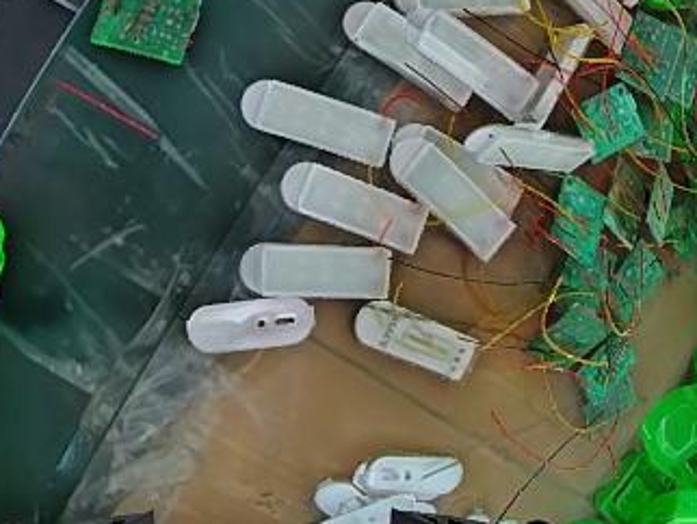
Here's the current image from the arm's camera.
The extra depth of the circuit board at column 613, row 358 over the white switch cover at column 204, row 334 is forty-five millimetres.
The white plastic strip at column 273, row 109 lies at roughly one hundred ninety-five millimetres from the camera.
Measured from the camera, the point at column 375, row 295 is two hundred fifteen millimetres away.
The distance from the camera to the point at column 221, row 27 comes out to one hundred ninety-one millimetres.
The z-distance from the camera to the point at column 299, row 180 is two hundred five millimetres.
The z-distance from the camera to the point at column 656, row 169 is two hundred thirty-three millimetres.
Along the camera's viewing axis, the point at column 161, row 118 is one hundred ninety-two millimetres out.
